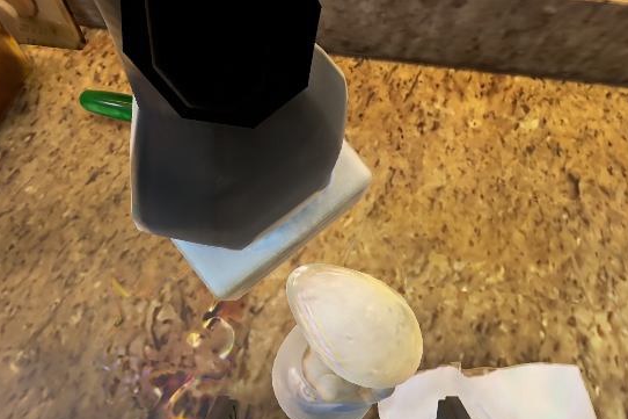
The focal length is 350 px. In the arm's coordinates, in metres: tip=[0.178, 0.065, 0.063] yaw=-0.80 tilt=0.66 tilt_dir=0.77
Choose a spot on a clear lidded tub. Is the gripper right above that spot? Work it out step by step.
Clear lidded tub: pixel (9, 66)
Going straight down, the gripper lands at: (336, 396)
Offset right in the image ≈ -0.279 m
Offset up in the image ≈ 0.251 m
Image right, in the arm's axes = (cos(yaw), sin(yaw)) = (cos(-0.80), sin(-0.80)) = (0.697, -0.717)
Image up, in the arm's axes = (-sin(yaw), cos(yaw)) = (0.717, 0.697)
Move = offset right × image right + offset up × image up = -0.279 × (0.697, -0.717) + 0.251 × (0.717, 0.697) = (-0.014, 0.375) m
Target = tip + move = (0.178, 0.065) + (-0.014, 0.375) = (0.164, 0.440) m
Length of the move = √((-0.014)² + 0.375²) = 0.375 m
Lined up (within 0.02 m)? 0.375 ≥ 0.02, so no
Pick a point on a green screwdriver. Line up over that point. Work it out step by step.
Green screwdriver: pixel (114, 101)
Going straight down, the gripper lands at: (336, 396)
Offset right in the image ≈ -0.181 m
Offset up in the image ≈ 0.215 m
Image right, in the arm's axes = (cos(yaw), sin(yaw)) = (cos(-0.80), sin(-0.80)) = (0.697, -0.717)
Image up, in the arm's axes = (-sin(yaw), cos(yaw)) = (0.717, 0.697)
Move = offset right × image right + offset up × image up = -0.181 × (0.697, -0.717) + 0.215 × (0.717, 0.697) = (0.028, 0.280) m
Target = tip + move = (0.178, 0.065) + (0.028, 0.280) = (0.206, 0.345) m
Length of the move = √(0.028² + 0.280²) = 0.281 m
Lined up already (within 0.02 m)? 0.281 ≥ 0.02, so no
